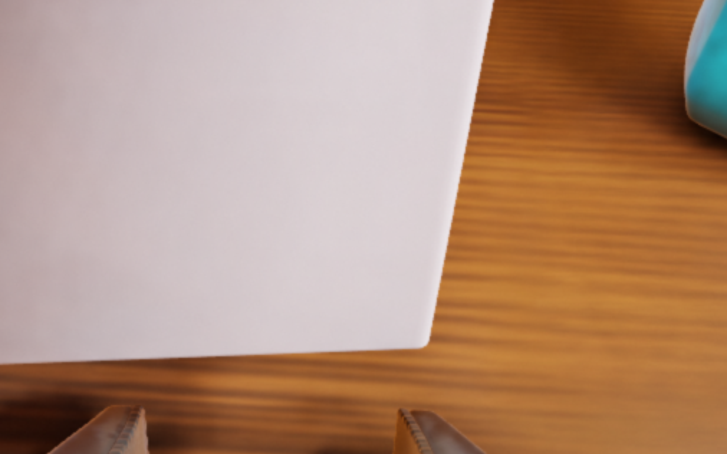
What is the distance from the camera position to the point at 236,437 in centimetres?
9.8

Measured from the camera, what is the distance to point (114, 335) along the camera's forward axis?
0.07m

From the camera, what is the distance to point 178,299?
0.07 m

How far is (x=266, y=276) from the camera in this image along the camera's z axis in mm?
68

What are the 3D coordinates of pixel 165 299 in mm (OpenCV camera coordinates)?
(-17, 6, 68)

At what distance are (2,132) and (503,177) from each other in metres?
0.09

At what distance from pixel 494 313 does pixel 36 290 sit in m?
0.07

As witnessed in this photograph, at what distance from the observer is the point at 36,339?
0.225 feet

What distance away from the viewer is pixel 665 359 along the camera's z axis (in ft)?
0.37

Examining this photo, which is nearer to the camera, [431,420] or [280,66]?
[280,66]

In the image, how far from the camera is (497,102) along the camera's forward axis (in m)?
0.15

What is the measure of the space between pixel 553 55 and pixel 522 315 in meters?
0.06

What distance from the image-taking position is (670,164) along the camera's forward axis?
5.47 inches

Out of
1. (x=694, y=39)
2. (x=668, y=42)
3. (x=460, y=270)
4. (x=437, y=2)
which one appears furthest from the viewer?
(x=668, y=42)

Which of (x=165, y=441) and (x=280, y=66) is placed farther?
(x=165, y=441)

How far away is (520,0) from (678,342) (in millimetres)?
83

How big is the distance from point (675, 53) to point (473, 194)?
0.06 meters

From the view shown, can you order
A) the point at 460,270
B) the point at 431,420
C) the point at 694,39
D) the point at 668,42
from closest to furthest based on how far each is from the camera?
the point at 431,420, the point at 460,270, the point at 694,39, the point at 668,42

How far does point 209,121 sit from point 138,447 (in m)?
0.04

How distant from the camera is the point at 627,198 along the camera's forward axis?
0.13m

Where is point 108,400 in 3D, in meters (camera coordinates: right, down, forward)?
(-0.032, 0.022, 0.100)

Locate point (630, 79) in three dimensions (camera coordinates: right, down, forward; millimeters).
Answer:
(49, -27, 154)
